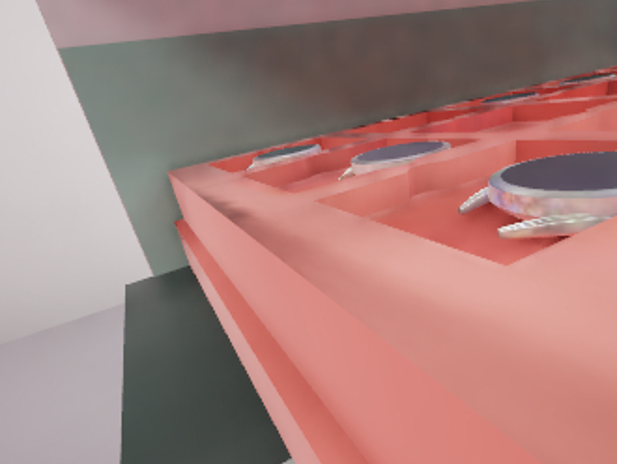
### Compared to the spot at 335,204, how much farther from the lens is the spot at 341,161, in inches? Digits only.
3.9

### Compared to the spot at 296,227, how much farther from the lens is the spot at 307,171, in inches? Digits only.
4.7

### Compared to the spot at 434,362, how much farther from the lens is the spot at 376,281, in inches? Digits only.
0.8

